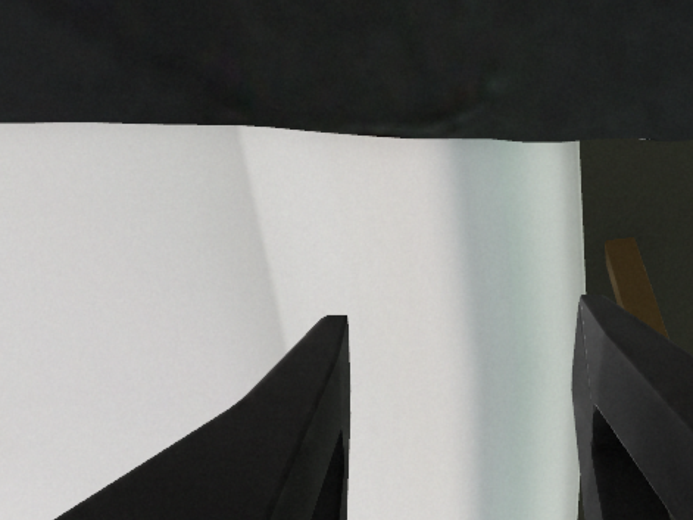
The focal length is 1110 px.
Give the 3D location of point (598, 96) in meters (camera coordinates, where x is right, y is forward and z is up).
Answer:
(0.045, 0.197, 0.029)

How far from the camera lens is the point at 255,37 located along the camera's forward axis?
200 mm

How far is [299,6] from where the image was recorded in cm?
19.5

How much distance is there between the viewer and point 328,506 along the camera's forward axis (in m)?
0.12

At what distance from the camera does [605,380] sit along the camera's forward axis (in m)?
0.11

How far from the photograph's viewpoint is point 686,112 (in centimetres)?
19.8

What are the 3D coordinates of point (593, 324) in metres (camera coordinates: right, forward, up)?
(0.027, 0.120, -0.007)

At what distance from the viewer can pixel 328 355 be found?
0.378 feet

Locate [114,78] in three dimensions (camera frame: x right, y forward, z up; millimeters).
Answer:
(-43, 206, 34)

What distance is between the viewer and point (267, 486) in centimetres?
8.2

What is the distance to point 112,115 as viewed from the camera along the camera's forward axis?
0.690 feet

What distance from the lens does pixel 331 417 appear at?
0.367 feet
